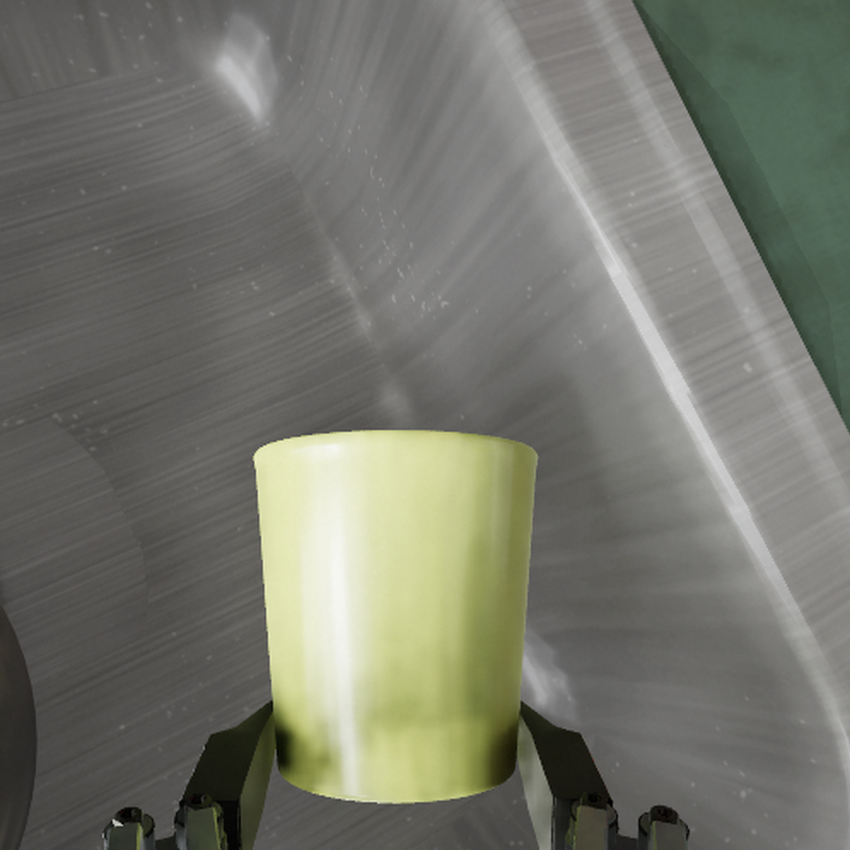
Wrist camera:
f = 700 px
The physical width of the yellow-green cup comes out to 6.7 cm.
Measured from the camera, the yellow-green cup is 16.8 cm away.
